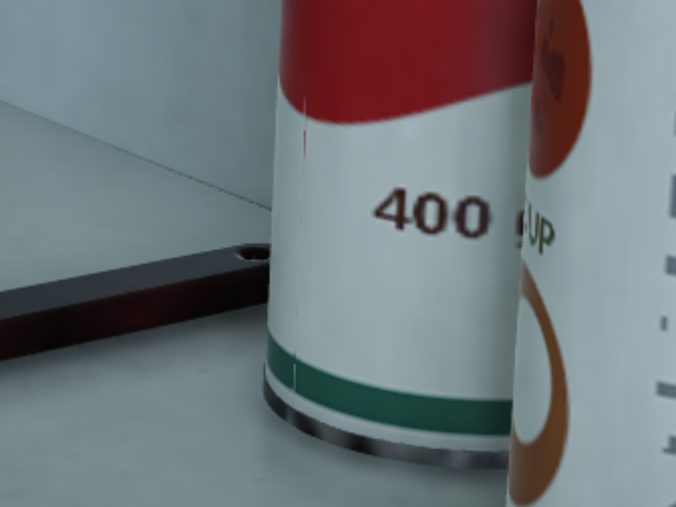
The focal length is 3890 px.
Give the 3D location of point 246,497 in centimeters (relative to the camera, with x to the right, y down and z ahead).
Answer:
(-1.5, 4.0, 63.6)

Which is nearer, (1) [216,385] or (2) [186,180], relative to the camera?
(1) [216,385]

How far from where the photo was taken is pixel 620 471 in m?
0.57

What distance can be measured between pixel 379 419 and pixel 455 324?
22 mm

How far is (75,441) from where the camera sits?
2.156 feet

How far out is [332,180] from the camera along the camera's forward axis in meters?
0.65

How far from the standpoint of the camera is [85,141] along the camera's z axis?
2.706 ft

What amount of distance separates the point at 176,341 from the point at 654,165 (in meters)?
0.17

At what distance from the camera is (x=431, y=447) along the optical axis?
653 mm

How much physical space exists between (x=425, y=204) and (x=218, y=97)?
15.7 centimetres

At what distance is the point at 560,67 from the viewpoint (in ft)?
1.85

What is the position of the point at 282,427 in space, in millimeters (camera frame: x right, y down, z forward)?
(-9, 30, 668)

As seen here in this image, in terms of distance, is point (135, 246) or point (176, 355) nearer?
point (176, 355)

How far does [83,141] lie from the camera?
825 millimetres

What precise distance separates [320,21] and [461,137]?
3.1 cm

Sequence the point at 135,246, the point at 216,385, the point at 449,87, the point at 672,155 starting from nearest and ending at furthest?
the point at 672,155 < the point at 449,87 < the point at 216,385 < the point at 135,246

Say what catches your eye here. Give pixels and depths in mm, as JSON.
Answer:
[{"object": "pastry brush", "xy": [7, 330], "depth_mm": 690}]

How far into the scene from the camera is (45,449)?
2.143 ft
